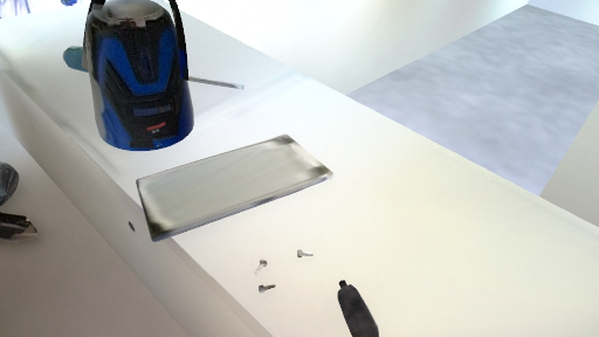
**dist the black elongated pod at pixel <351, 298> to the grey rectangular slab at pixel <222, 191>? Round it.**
approximately 15 centimeters

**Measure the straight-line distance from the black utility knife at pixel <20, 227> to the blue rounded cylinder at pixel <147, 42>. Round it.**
approximately 30 centimeters

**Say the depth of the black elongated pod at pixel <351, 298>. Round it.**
approximately 29 centimeters

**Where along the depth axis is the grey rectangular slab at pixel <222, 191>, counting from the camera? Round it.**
approximately 37 centimeters

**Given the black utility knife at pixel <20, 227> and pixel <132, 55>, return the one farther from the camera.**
the black utility knife at pixel <20, 227>

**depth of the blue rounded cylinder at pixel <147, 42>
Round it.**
approximately 37 centimeters

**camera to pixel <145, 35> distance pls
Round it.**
approximately 36 centimeters

